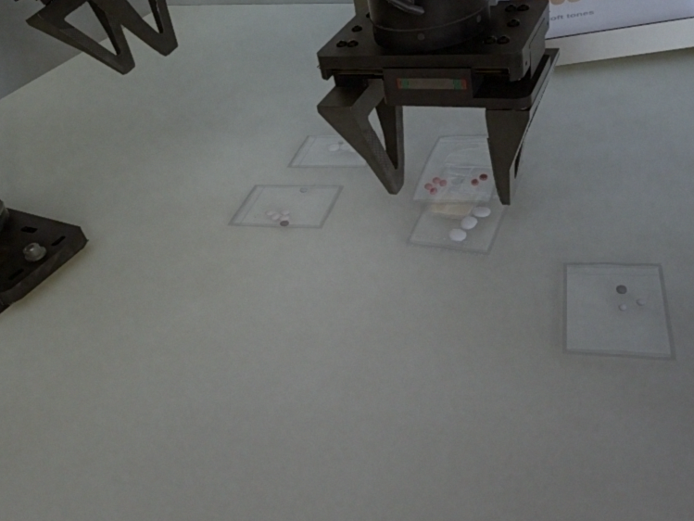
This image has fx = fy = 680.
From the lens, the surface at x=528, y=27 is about 12.1 inches away.
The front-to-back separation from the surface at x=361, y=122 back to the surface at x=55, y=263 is 2.8 inches.
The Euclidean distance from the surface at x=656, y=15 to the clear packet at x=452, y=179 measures 9.1 inches.
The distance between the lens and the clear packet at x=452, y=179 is 15.6 inches.
